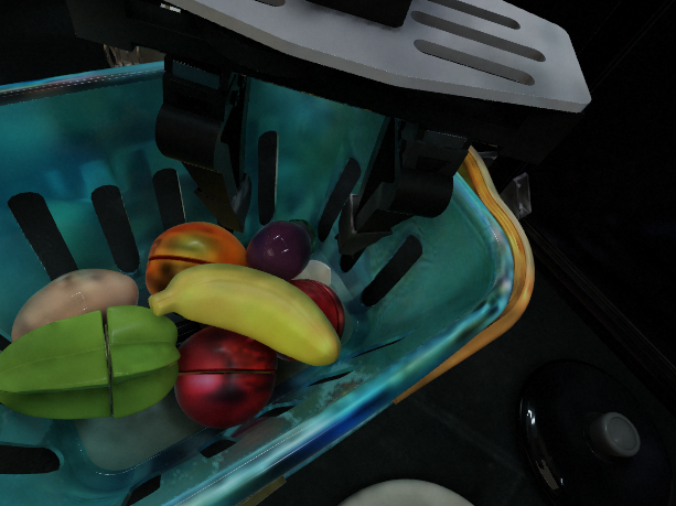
### From the green toy star fruit near (138,331), how far is the black toy pot lid near (589,412)?
Straight line: 29.3 cm.

### Depth to the orange toy fruit near (182,237), please.
About 23.3 cm from the camera.

### Guess how far the green toy star fruit near (138,331) is from the lens.
Estimated at 19.8 cm.

### 40 cm: is the black toy pot lid near (589,412) farther than that from the camera? Yes or no?
no

### distance camera the point at (256,236)
24.7 cm.

